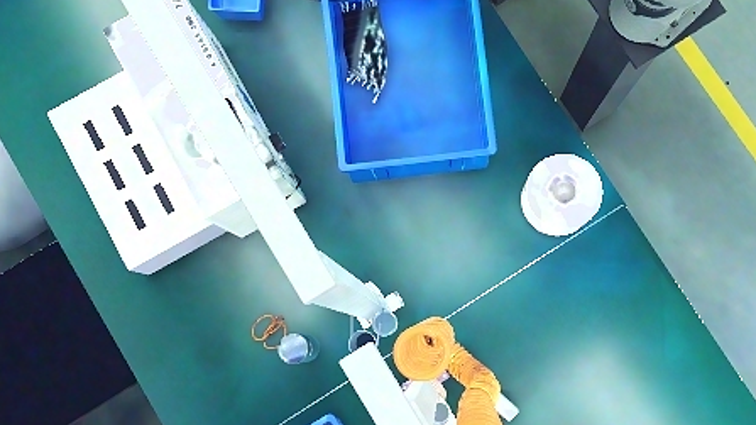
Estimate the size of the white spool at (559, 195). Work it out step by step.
Actual span ≈ 19.5 cm
Edges: (531, 224), (590, 165)
Span in pixels = √((590 − 531)² + (224 − 165)²) = 83 px
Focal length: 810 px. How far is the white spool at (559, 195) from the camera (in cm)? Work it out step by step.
Depth = focal length × actual span / span in pixels = 810 × 19.5 / 83 = 190.3 cm
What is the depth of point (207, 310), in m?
1.853
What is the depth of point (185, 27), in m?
1.610
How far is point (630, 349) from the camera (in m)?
1.817
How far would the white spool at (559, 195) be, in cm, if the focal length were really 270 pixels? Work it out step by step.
Depth = focal length × actual span / span in pixels = 270 × 19.5 / 83 = 63.4 cm
